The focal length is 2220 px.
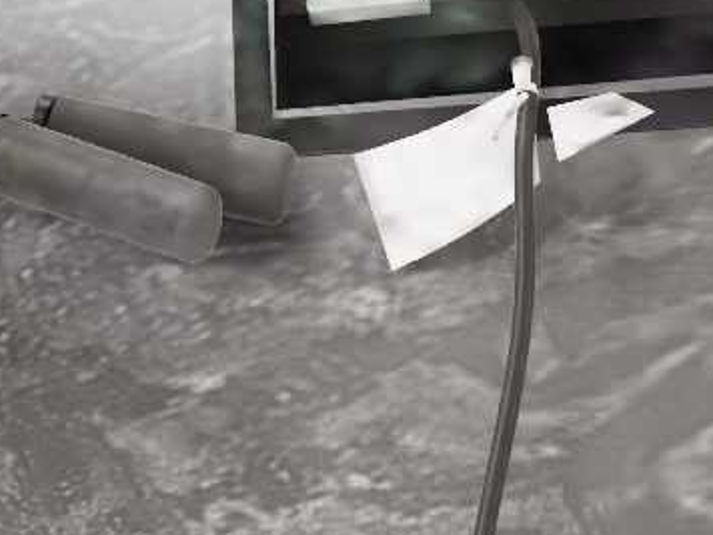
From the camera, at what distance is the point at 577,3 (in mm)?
875

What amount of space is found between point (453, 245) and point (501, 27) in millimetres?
120

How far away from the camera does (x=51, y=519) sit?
779mm

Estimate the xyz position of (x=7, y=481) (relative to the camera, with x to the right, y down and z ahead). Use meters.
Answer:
(-0.122, 0.075, 0.788)

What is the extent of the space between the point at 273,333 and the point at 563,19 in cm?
18.6

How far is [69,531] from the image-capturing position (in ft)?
2.548

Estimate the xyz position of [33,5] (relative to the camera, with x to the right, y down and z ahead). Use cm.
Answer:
(-12.8, -10.4, 87.9)

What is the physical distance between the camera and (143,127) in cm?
81.7

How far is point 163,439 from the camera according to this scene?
2.587 ft

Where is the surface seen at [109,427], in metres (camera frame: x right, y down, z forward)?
(-0.087, 0.056, 0.793)

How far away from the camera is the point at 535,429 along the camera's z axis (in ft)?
2.543

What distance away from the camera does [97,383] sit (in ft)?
2.629

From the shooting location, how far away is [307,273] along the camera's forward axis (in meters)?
0.812

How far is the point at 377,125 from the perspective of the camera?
837mm

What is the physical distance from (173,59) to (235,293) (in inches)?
4.18

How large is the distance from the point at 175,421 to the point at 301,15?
18.1 centimetres
